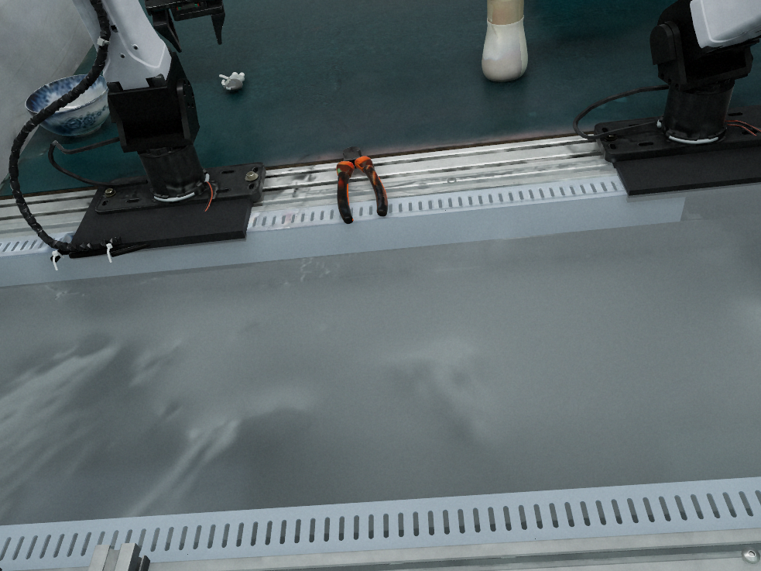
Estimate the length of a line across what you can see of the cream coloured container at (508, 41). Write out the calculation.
True size ≈ 5.4 cm
Opposite edges: (484, 41), (525, 41)
Apparent size = 525 - 484 = 41 px
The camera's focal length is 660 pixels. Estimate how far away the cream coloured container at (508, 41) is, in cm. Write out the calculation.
Distance = focal length × true size / apparent size = 660 × 5.4 / 41 = 86.9 cm
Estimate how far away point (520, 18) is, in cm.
86.5
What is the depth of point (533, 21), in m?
1.04
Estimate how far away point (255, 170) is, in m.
0.81
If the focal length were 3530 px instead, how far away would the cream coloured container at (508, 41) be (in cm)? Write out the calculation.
Distance = focal length × true size / apparent size = 3530 × 5.4 / 41 = 464.9 cm
